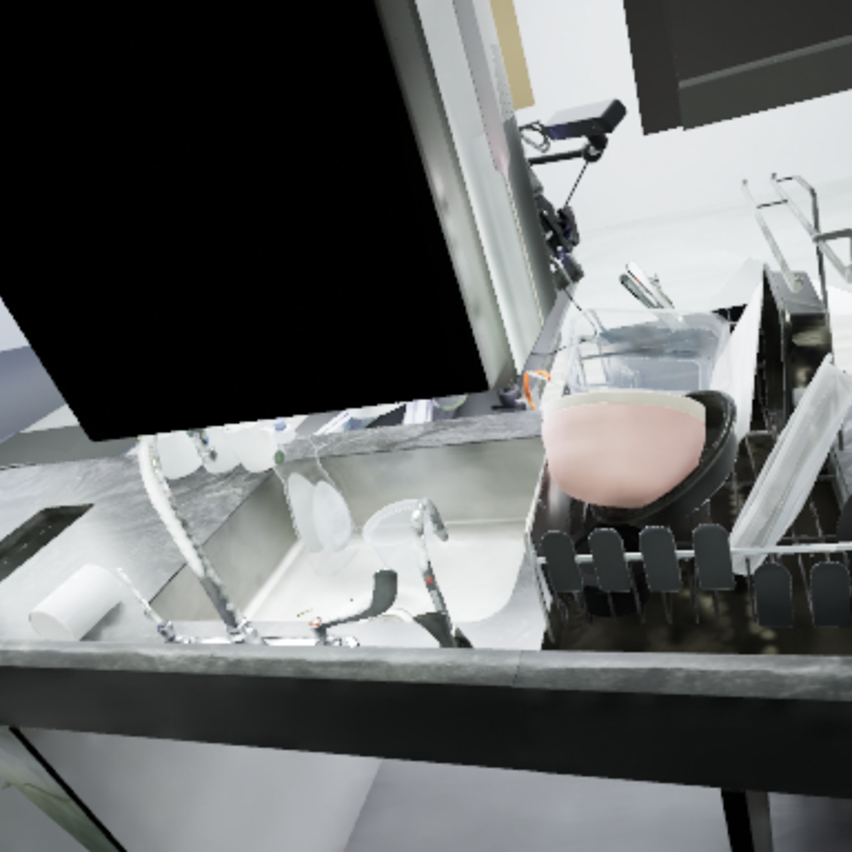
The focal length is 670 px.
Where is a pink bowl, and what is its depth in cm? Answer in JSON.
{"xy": [593, 435], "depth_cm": 56.9}
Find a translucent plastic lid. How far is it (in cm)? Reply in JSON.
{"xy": [795, 471], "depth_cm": 47.1}
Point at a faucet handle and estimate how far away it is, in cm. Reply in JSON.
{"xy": [387, 584], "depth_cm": 66.3}
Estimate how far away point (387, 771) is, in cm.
147.6
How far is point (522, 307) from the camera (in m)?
0.451
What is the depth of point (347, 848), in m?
1.344
